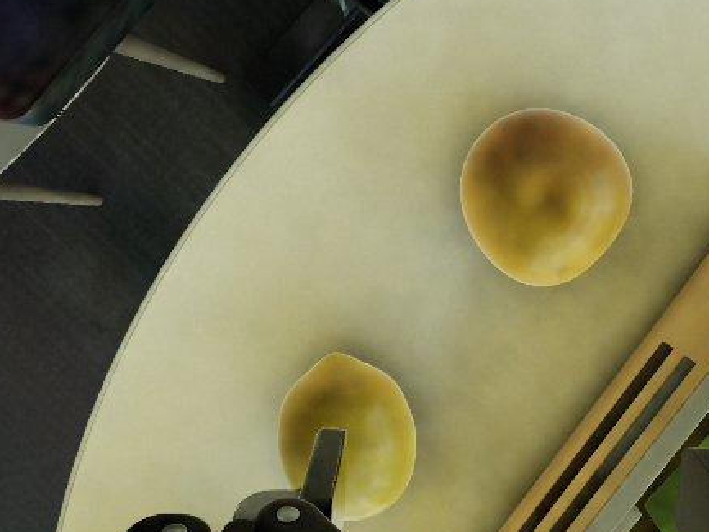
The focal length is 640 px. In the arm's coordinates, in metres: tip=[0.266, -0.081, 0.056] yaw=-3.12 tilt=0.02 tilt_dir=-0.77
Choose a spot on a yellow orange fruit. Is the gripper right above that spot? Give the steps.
Yellow orange fruit: at (552, 167)
Spot straight below the gripper: (473, 349)
Error right in the image: about 0.016 m
Error up in the image: about 0.077 m
Image right, in the arm's axes = (cos(yaw), sin(yaw)) = (cos(-3.12), sin(-3.12)) = (-1.000, -0.022)
Image up, in the arm's axes = (-sin(yaw), cos(yaw)) = (0.022, -1.000)
Move = error right * image right + error up * image up = 0.016 * (-1.000, -0.022) + 0.077 * (0.022, -1.000) = (-0.014, -0.077) m
New position = tip + move = (0.266, -0.081) + (-0.014, -0.077) = (0.252, -0.158) m
Distance to move = sqrt((-0.014)^2 + (-0.077)^2) = 0.078 m
Lined up (within 0.02 m)? 0.078 >= 0.02, so no
